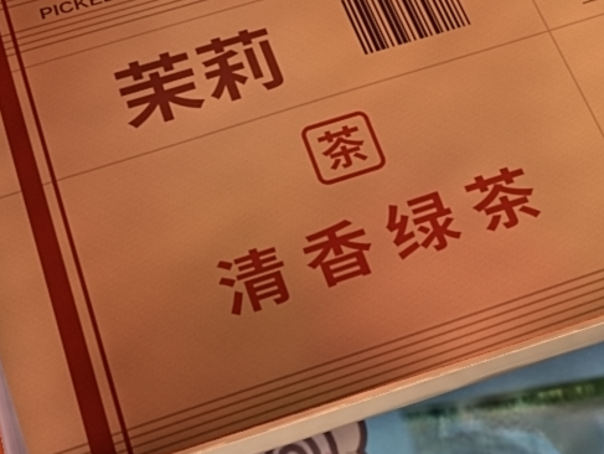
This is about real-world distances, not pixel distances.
The Euclidean distance from the spot at <161, 1> to the spot at <450, 124> measures 3.9 inches.
Between the spot at <180, 448> and the spot at <197, 409>, the distance is 0.4 inches.
Measured point to point, the spot at <202, 62> and the spot at <318, 112> are 1.5 inches apart.
From where the picture was taken, the spot at <202, 62> is about 12.1 inches away.
